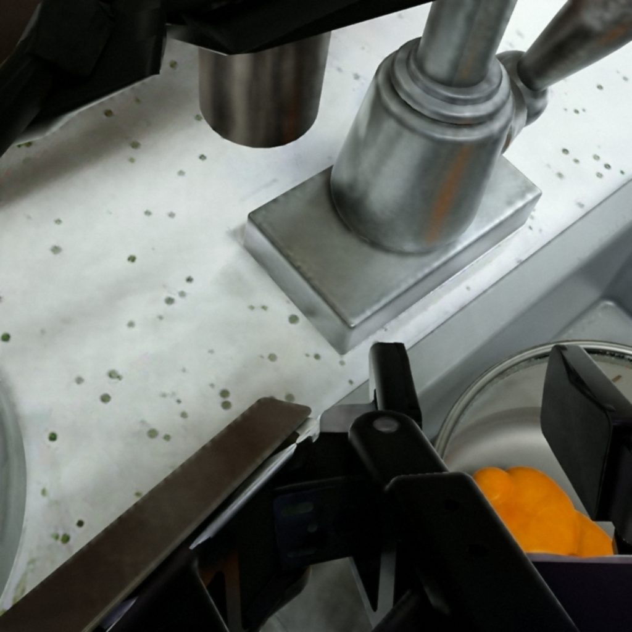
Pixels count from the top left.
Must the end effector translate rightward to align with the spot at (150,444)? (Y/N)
N.
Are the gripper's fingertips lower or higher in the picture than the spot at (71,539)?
Higher.
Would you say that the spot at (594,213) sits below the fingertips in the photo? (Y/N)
N.
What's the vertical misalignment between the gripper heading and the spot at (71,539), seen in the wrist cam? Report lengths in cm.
5.1 cm down.
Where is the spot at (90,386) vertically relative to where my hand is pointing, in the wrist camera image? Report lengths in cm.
2.2 cm down.
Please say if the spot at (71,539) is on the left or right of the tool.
Left.
